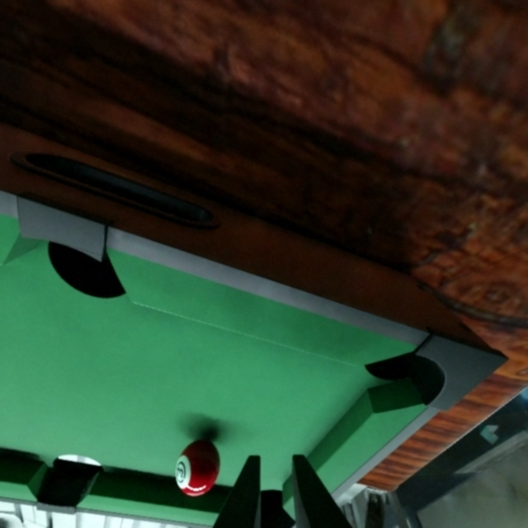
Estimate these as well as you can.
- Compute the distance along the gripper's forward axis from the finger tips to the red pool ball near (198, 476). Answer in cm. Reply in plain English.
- The approach-axis offset between the TCP and the red pool ball near (198, 476) is 3.7 centimeters.
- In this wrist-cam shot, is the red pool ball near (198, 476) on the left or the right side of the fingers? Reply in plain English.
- To bring the tool in line with the red pool ball near (198, 476), nudge it left.
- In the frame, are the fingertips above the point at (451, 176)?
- No.
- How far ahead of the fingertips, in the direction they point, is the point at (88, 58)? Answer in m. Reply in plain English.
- The forward offset of the point at (88, 58) from the gripper's fingertips along the approach axis is 0.065 meters.
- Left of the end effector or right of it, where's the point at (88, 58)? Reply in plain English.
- With the gripper as reference, the point at (88, 58) sits to the left.
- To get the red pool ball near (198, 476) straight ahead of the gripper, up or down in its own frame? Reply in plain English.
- In the gripper's frame, the vertical direction toward the red pool ball near (198, 476) is down.
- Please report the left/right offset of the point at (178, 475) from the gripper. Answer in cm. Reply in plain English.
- Taken left-right from the claw, the point at (178, 475) is located 5.2 centimeters left.
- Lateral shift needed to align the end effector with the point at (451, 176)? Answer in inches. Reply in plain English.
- The left-right offset of the point at (451, 176) with respect to the end effector is 4.1 inches right.
